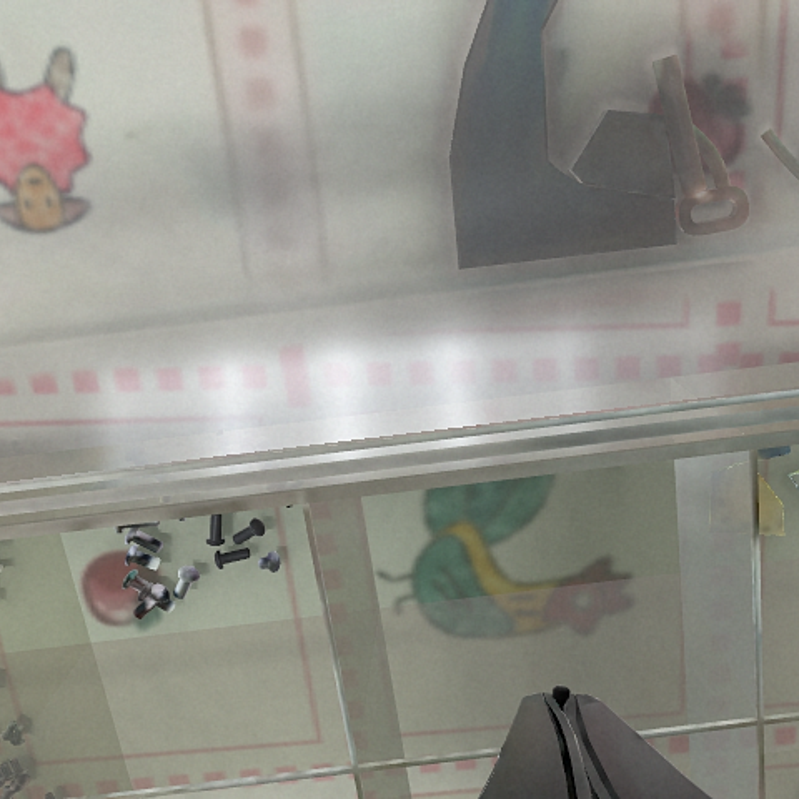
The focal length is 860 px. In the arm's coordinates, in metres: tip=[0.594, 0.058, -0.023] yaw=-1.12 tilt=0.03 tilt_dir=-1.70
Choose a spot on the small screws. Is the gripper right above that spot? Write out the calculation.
Small screws: pixel (140, 611)
Going straight down, the gripper lands at: (514, 523)
Error right in the image ~ -0.069 m
Error up in the image ~ -0.016 m
Image right, in the arm's axes = (cos(yaw), sin(yaw)) = (cos(-1.12), sin(-1.12)) = (0.436, -0.900)
Image up, in the arm's axes = (-sin(yaw), cos(yaw)) = (0.900, 0.436)
Move = error right * image right + error up * image up = -0.069 * (0.436, -0.900) + (-0.016) * (0.900, 0.436) = (-0.044, 0.055) m
Goal = tip + move = (0.594, 0.058) + (-0.044, 0.055) = (0.550, 0.113) m
Distance to move = sqrt((-0.044)**2 + 0.055**2) = 0.070 m
Lined up (within 0.02 m)? 0.070 >= 0.02, so no
